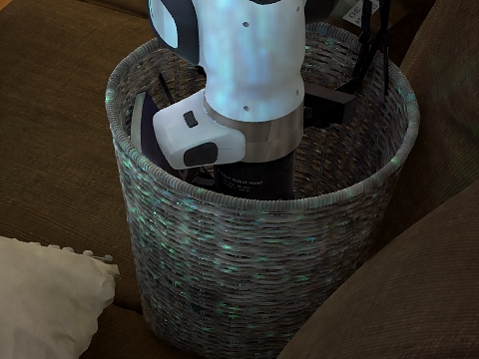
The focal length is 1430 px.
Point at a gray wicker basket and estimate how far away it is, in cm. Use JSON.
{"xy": [149, 186], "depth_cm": 123.0}
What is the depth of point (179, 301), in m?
1.32
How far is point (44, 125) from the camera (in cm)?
165.3
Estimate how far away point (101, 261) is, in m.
1.41
